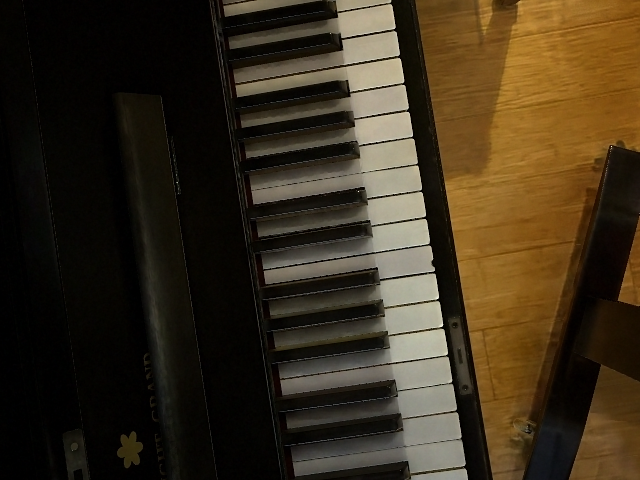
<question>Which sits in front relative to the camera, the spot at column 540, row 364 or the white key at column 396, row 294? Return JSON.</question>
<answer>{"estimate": "white key at column 396, row 294"}</answer>
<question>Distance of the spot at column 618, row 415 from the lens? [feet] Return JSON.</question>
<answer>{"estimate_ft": 4.4}</answer>
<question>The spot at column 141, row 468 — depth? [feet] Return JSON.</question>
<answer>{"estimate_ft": 1.5}</answer>
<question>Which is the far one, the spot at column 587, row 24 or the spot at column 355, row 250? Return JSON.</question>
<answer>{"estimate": "spot at column 587, row 24"}</answer>
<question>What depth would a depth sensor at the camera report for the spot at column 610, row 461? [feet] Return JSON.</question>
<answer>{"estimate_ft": 4.4}</answer>
